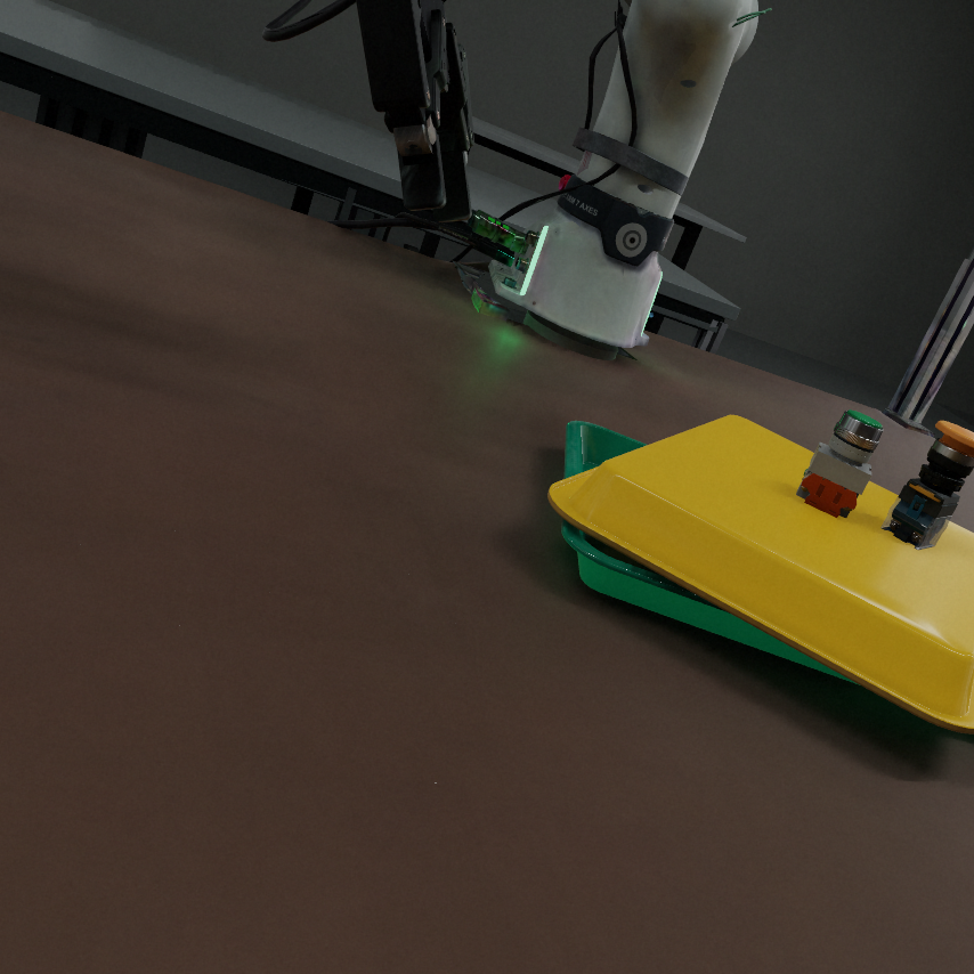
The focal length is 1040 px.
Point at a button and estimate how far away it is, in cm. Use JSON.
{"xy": [940, 480], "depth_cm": 65.6}
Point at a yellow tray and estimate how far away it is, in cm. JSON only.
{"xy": [910, 605], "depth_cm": 55.4}
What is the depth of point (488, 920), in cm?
31.8
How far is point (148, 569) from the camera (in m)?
0.416
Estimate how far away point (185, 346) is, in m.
0.656
